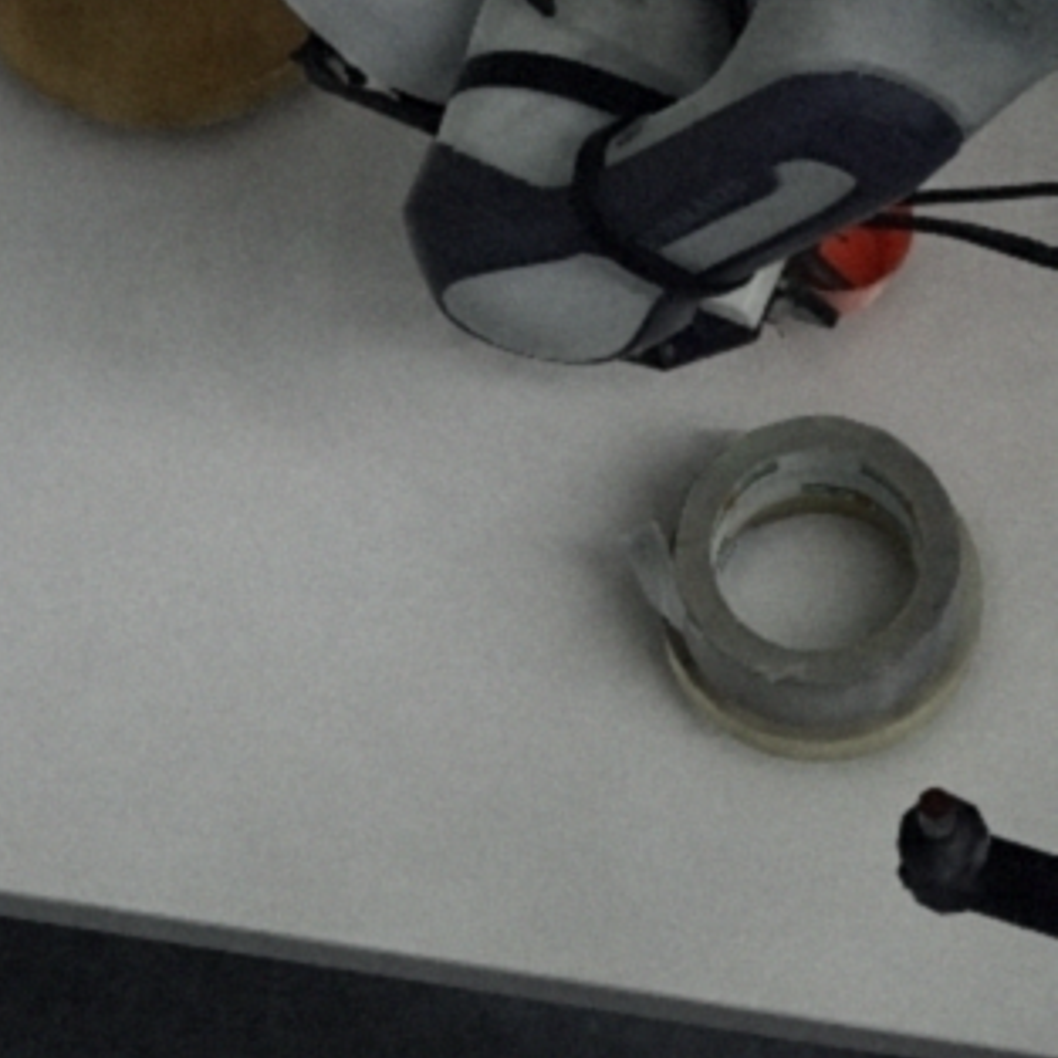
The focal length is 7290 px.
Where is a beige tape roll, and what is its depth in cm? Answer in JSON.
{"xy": [741, 725], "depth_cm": 261.9}
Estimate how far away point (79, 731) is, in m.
2.672
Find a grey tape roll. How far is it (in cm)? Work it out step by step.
Location: (867, 481)
Edge pixels: (726, 449), (908, 695)
Apparent size = √((908 - 726)² + (695 - 449)²) = 306 px
Real size ≈ 11.0 cm
Depth = focal length · real size / apparent size = 7290 · 11.0 / 306 = 262.1 cm
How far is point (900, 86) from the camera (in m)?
2.251
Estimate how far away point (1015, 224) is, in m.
2.690
